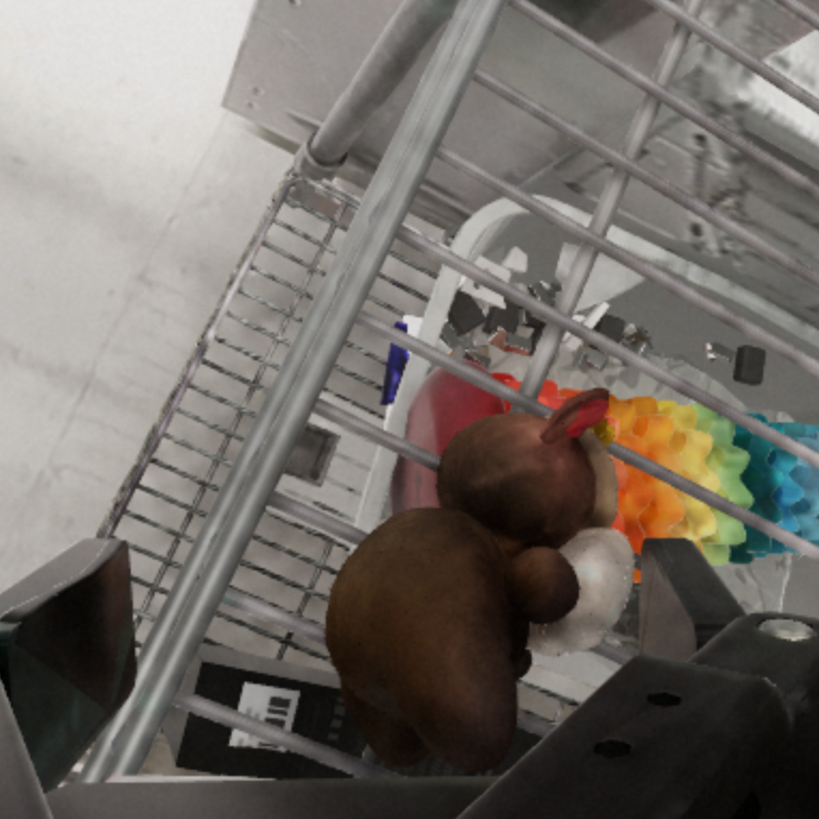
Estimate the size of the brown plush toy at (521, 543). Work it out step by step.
Physical size ≈ 7.2 cm
Opposite edges: (362, 733), (615, 432)
Apparent size = sqrt((615 - 362)^2 + (733 - 432)^2) = 393 px
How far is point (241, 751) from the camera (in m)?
0.643
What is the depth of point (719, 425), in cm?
65.9
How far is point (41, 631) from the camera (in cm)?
11.5
